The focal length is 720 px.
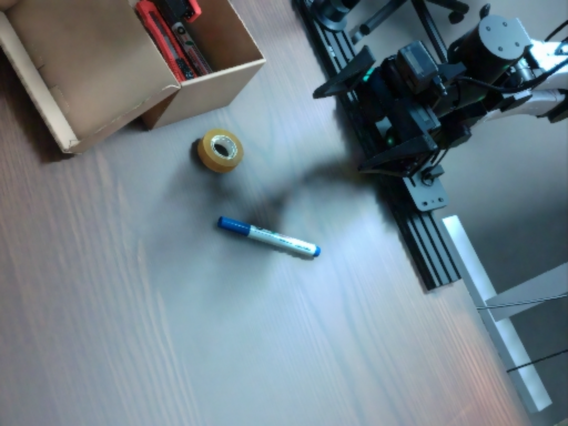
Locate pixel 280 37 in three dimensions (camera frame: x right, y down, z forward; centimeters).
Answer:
(-0.6, -26.2, 107.4)

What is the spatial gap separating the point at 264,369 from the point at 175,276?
0.146 metres

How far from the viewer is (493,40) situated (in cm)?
77.5

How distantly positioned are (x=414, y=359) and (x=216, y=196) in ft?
1.089

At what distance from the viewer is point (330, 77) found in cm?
109.0

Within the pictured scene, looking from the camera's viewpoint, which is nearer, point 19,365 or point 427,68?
point 19,365

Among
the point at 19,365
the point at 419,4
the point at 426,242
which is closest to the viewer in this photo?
the point at 19,365

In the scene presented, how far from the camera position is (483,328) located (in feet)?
3.369

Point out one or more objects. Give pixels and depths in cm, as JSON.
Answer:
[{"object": "blue capped marker", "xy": [256, 233], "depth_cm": 87.6}, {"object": "yellow tape roll", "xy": [232, 141], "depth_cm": 91.4}, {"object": "red box cutter", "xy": [162, 29], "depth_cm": 94.6}]

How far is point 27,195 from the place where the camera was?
2.500 feet

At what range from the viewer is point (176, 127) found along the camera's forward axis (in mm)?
903

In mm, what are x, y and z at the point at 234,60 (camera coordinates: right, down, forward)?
(-63, -196, 925)

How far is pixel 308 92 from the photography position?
3.459 ft

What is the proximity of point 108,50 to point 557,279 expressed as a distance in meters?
1.511

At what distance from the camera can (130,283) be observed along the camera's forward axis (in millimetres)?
779

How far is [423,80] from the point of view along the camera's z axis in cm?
73.7

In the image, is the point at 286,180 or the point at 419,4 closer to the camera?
the point at 286,180

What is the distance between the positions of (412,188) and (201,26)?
36.1cm
